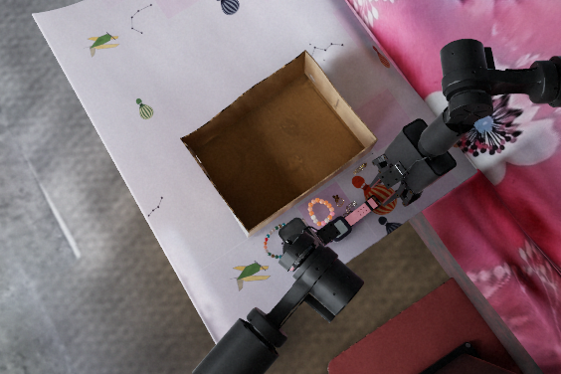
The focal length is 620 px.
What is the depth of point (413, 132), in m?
0.99
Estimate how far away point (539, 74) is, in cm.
84.1
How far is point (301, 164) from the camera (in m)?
1.27
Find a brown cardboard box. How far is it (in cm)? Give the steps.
Position in the image: (291, 124)
Opposite edges: (214, 187), (341, 97)
Size in pixels = √((341 - 214)² + (187 - 97)²) = 156 px
Real size ≈ 31.5 cm
Depth = focal length × real size / size in pixels = 620 × 31.5 / 156 = 125.2 cm
